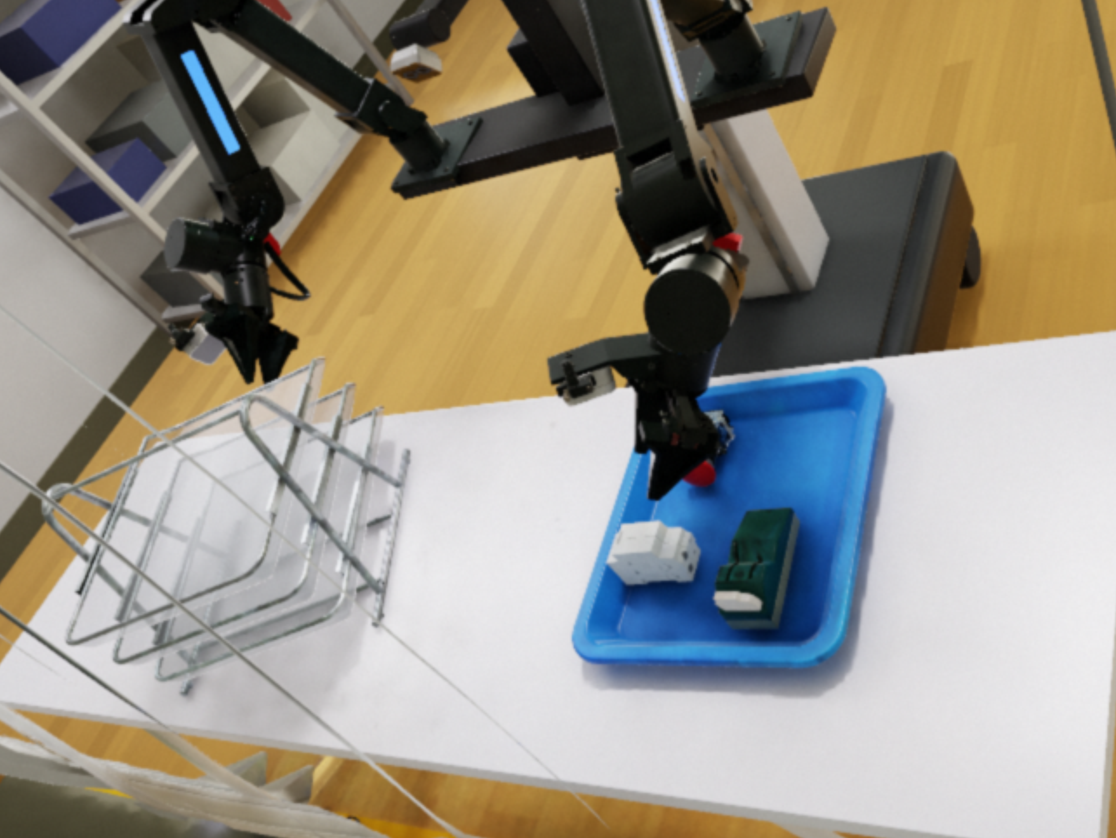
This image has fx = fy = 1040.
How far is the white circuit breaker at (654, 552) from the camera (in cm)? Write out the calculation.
Real size ≈ 8.2 cm
Edges: (610, 552), (700, 552)
Size in the image = 700 − 610 = 90 px
Distance = focal length × real size / size in the image = 1040 × 8.2 / 90 = 94.8 cm
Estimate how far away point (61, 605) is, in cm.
143.7
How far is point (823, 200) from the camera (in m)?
1.91
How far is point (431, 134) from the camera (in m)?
1.46
